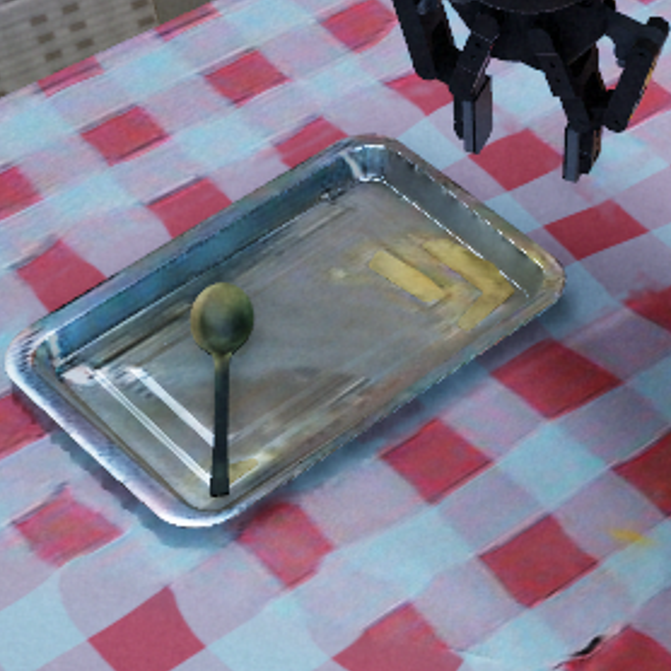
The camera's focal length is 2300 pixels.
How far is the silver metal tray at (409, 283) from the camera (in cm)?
125.6
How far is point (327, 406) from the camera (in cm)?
117.1
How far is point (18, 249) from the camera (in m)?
1.282
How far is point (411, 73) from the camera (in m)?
1.376
